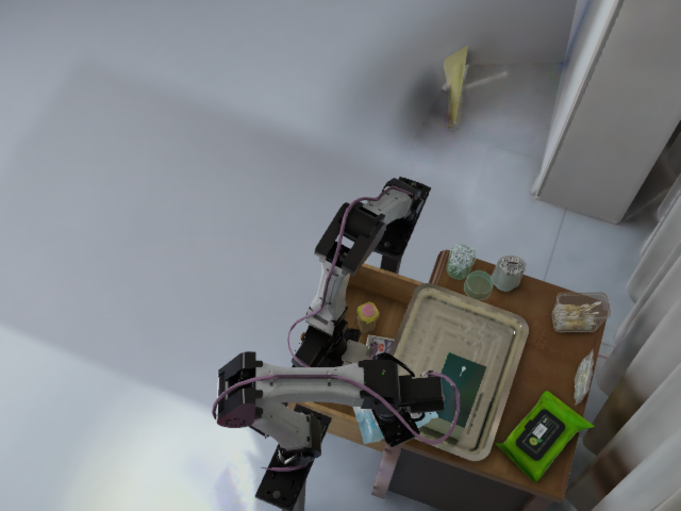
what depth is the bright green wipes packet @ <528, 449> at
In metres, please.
approx. 1.96 m
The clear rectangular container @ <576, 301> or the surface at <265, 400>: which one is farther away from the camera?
the clear rectangular container @ <576, 301>
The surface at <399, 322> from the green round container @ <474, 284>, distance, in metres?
approx. 0.30 m
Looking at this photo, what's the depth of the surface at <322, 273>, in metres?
approx. 1.92 m
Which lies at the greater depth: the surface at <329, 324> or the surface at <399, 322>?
the surface at <399, 322>
